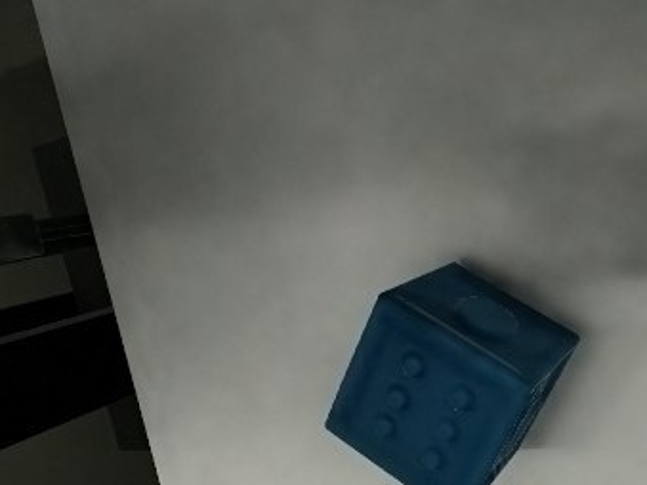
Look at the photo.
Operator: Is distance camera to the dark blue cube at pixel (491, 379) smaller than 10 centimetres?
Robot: no
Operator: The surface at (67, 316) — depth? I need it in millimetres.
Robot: 1270 millimetres
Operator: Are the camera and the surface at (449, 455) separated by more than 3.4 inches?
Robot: yes
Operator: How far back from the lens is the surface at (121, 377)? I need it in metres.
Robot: 0.608 metres
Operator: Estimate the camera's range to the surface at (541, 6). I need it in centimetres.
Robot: 22.4 centimetres
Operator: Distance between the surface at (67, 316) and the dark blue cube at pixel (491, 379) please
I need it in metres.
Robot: 1.174 metres
